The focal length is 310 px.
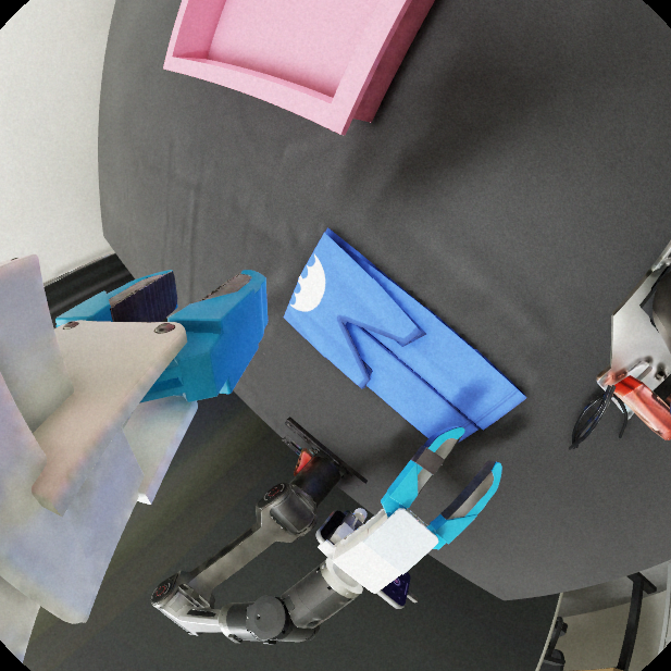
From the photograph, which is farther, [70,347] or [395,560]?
[395,560]

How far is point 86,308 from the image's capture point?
111mm

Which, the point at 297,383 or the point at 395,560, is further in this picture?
the point at 297,383

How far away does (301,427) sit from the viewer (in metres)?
0.607

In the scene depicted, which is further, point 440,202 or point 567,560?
point 567,560

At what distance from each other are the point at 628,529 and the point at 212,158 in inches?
34.75

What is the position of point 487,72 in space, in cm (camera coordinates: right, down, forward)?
(13.3, -23.1, 18.2)

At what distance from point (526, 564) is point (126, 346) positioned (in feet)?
2.344

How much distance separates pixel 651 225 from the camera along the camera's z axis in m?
0.157

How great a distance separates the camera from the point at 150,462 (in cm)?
7.5

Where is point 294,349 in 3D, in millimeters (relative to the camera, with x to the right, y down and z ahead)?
(-67, 23, 507)

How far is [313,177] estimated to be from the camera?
1.115 ft

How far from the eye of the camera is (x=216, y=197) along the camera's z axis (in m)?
0.453

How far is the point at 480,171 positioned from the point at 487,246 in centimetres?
7.2

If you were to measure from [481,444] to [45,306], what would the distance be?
1.448 ft

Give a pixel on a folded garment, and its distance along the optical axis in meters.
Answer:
[338,323], 0.397 meters

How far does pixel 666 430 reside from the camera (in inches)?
6.25

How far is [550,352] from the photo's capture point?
0.882 feet
